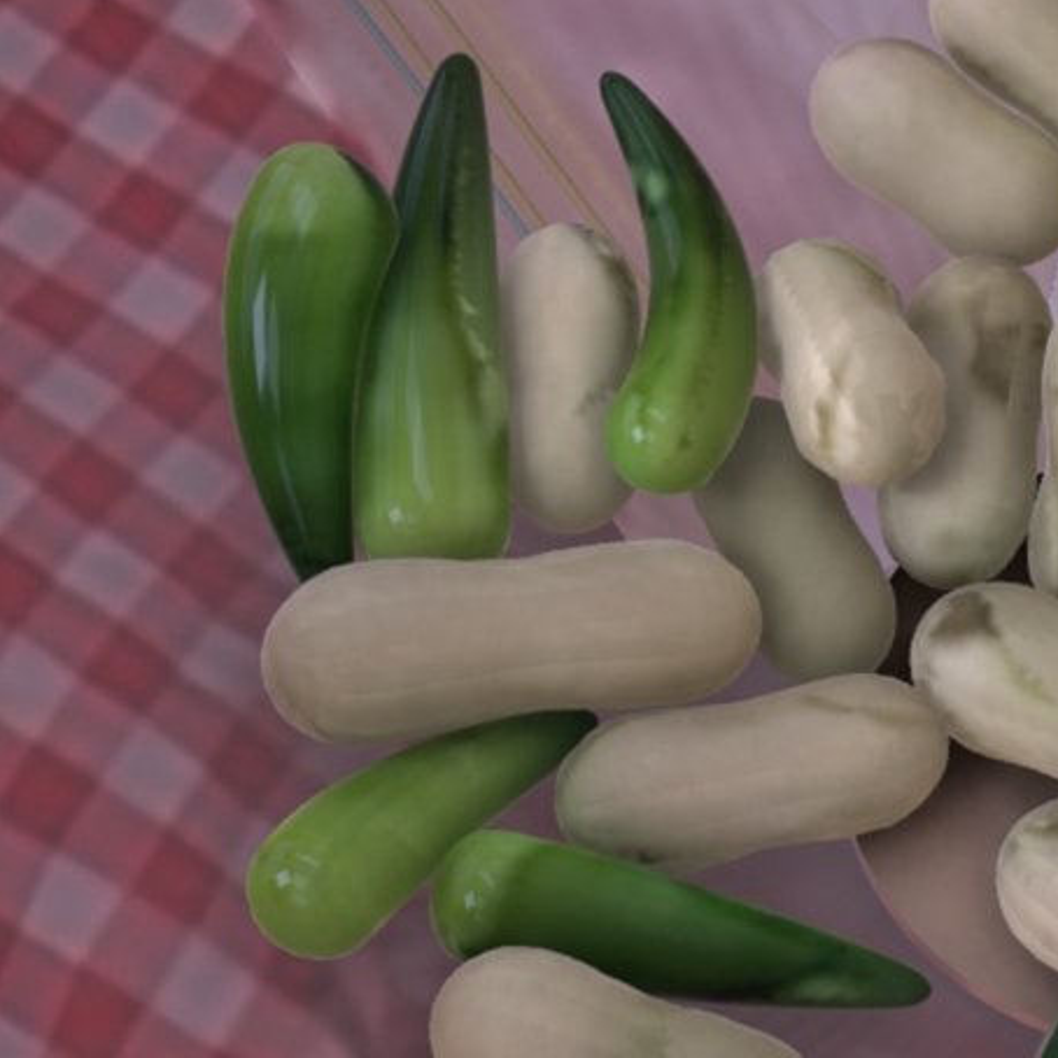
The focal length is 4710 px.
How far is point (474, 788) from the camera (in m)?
0.42
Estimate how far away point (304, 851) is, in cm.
40.7
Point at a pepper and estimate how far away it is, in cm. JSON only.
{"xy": [301, 427], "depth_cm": 42.9}
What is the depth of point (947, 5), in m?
0.46
